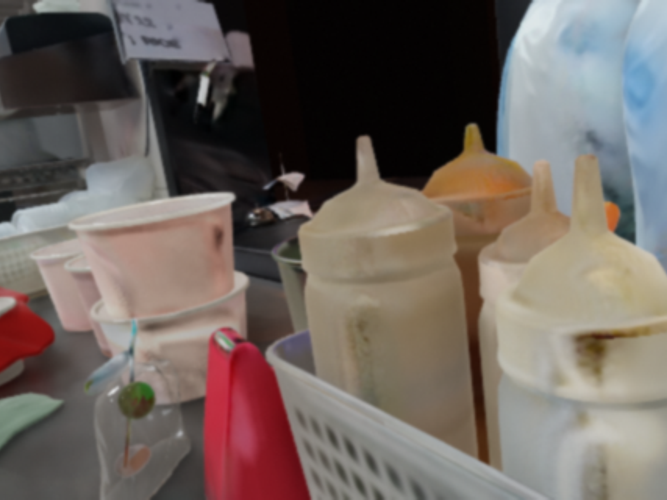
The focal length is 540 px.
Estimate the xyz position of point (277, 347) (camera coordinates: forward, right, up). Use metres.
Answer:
(0.246, -0.026, -0.045)

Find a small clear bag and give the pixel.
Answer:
(135, 469)

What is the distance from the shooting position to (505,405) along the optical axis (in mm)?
153

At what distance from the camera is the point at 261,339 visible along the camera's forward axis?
1.871 feet

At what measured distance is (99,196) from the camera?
3.245ft

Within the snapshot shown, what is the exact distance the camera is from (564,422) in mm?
136

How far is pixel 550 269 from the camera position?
14.1cm

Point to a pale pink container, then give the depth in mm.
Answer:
[188, 249], 422 mm

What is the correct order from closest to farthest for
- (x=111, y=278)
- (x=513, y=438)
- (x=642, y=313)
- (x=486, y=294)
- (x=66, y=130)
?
(x=642, y=313), (x=513, y=438), (x=486, y=294), (x=111, y=278), (x=66, y=130)

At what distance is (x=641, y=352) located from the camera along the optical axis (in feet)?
0.413

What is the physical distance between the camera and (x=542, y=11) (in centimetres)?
31.0

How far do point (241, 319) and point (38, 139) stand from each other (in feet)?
3.037

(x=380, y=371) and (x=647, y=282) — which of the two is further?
(x=380, y=371)

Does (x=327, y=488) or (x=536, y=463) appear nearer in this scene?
(x=536, y=463)

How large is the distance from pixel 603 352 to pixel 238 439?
0.204 metres

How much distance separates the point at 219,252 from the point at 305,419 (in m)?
0.246

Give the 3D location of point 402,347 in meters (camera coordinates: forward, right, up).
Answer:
(0.199, 0.025, -0.036)

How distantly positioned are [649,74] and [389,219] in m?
0.168

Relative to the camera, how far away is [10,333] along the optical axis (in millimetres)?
524
